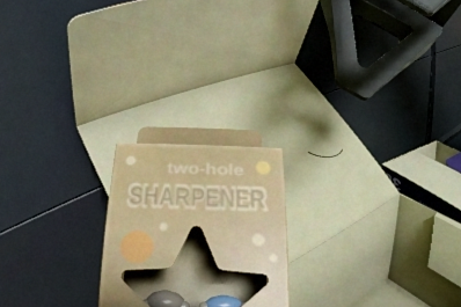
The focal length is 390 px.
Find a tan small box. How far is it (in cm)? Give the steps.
Location: (176, 302)
Edge pixels: (102, 267), (288, 274)
Span in the image = sqrt((288 - 102)^2 + (274 - 267)^2) = 186 px
Real span: about 5.0 cm
Distance = focal length * real span / span in the image = 390 * 5.0 / 186 = 10.5 cm
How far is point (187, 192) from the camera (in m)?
0.109
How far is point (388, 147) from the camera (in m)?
0.484
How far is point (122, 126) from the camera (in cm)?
27.2
